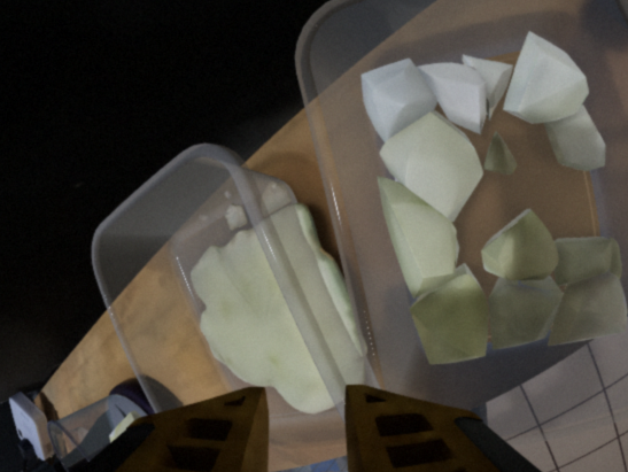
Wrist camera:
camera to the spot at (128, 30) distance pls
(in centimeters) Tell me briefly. The distance from the camera to the spot at (128, 30) is 8.5 centimeters.
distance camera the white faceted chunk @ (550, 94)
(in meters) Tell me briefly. The white faceted chunk @ (550, 94) appears at a camera distance of 0.105 meters.
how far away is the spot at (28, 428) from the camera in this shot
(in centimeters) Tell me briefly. The range from the camera to the spot at (28, 428) is 35.9 centimeters.
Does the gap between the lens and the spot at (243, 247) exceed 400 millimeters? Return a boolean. False
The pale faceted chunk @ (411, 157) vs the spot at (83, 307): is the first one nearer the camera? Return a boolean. True
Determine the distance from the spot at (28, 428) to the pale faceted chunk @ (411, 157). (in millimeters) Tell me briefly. From the spot at (28, 428) to the pale faceted chunk @ (411, 157) it is 661 millimeters.
